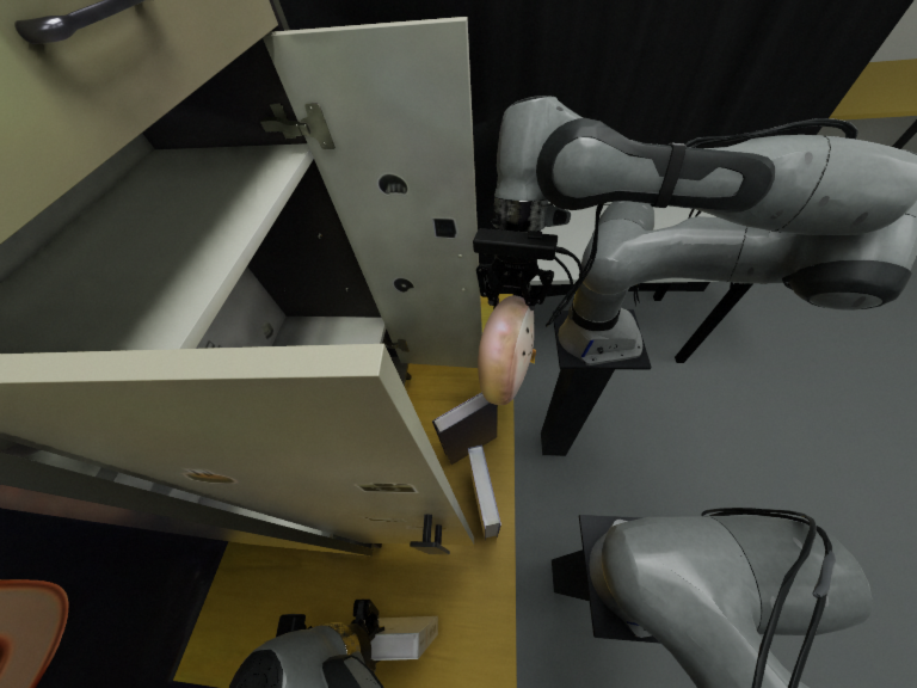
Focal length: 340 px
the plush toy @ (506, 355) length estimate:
7.8 inches.
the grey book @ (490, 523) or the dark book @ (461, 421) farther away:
The dark book.
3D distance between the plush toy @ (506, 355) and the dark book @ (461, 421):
11.1 inches.
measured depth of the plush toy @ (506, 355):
22.9 inches.
